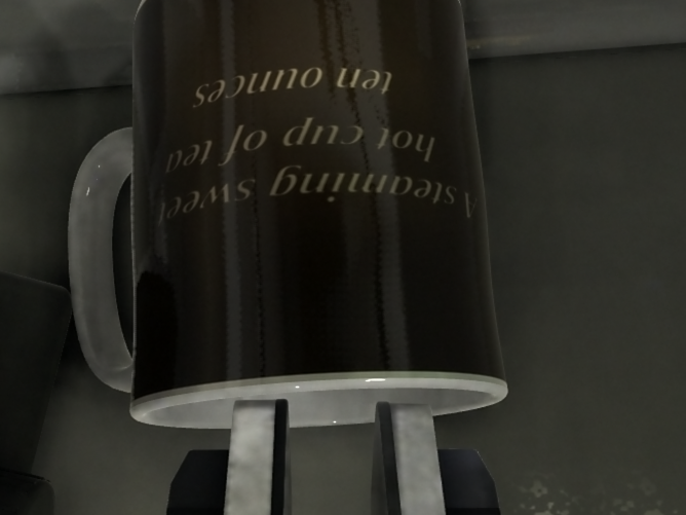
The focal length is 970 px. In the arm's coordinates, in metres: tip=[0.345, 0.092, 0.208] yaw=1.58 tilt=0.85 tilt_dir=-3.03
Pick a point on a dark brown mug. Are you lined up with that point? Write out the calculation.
Dark brown mug: pixel (319, 85)
Going straight down, the gripper lands at: (384, 463)
Error right in the image ≈ -0.008 m
Error up in the image ≈ 0.077 m
Image right, in the arm's axes = (cos(yaw), sin(yaw)) = (cos(1.58), sin(1.58)) = (-0.009, 1.000)
Image up, in the arm's axes = (-sin(yaw), cos(yaw)) = (-1.000, -0.009)
Move = error right * image right + error up * image up = -0.008 * (-0.009, 1.000) + 0.077 * (-1.000, -0.009) = (-0.077, -0.009) m
Target = tip + move = (0.345, 0.092) + (-0.077, -0.009) = (0.268, 0.083) m
Distance to move = sqrt((-0.077)^2 + (-0.009)^2) = 0.078 m
Lined up (within 0.02 m)? 0.078 >= 0.02, so no
